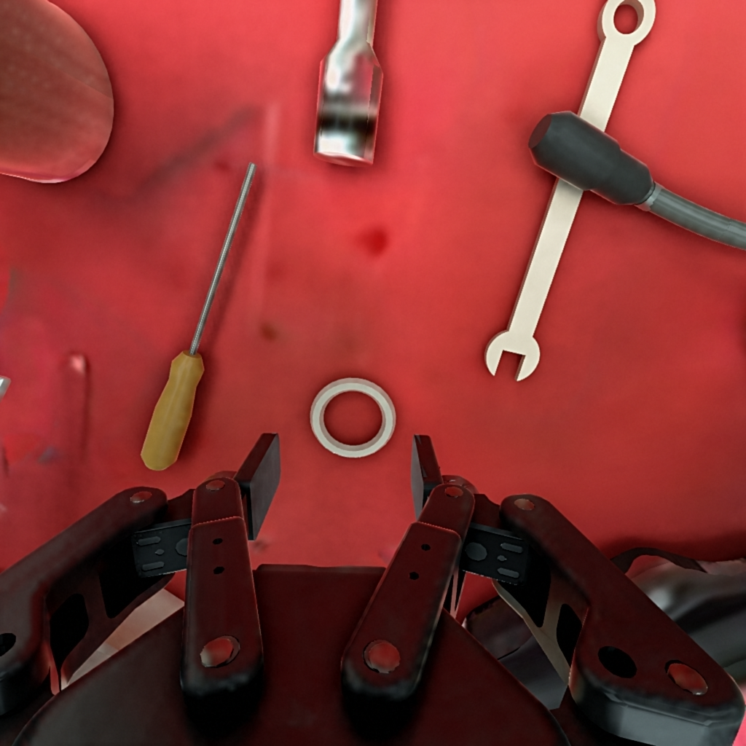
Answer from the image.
[request] left or right to line up w/ the off-white ring seen at (323, 395)? Reply in plain English.
[reply] From what I can see, left.
[request] For alignment with the small screwdriver seen at (175, 398), what lateral step should the arm take? Reply in plain English.
[reply] I'd say 7.8 cm left.
[request] Give the two-axis move, ignoring depth, that centers the gripper on the curved grey tube seen at (556, 140). Reply in plain English.
[reply] I'd say 7.4 cm right and 11.5 cm up.
